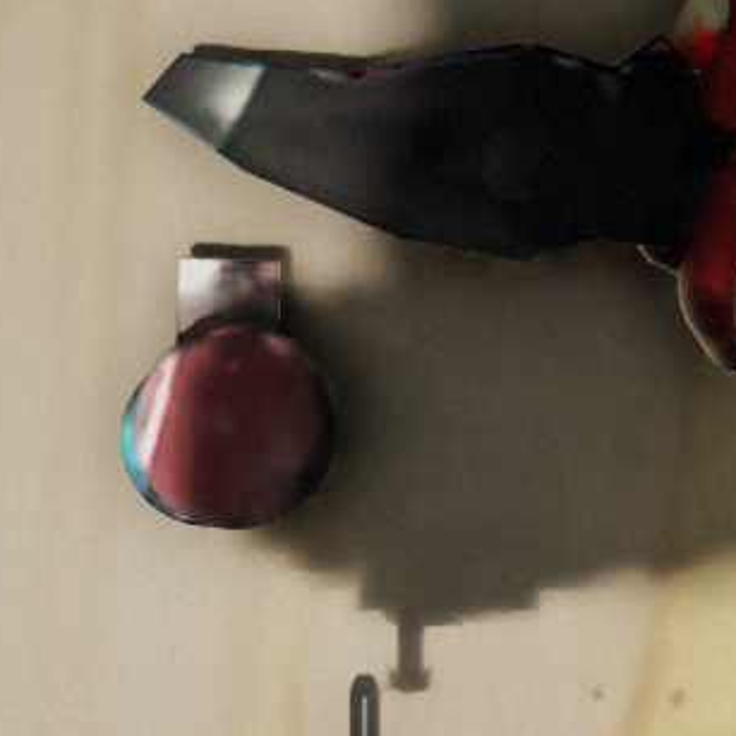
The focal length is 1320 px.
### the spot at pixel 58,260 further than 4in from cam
yes

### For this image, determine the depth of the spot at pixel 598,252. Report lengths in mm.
208mm

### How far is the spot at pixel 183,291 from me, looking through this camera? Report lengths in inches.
7.9in

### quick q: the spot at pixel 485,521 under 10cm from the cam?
no

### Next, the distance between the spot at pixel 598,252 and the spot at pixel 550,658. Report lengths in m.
0.065m

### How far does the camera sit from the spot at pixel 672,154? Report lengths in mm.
187mm

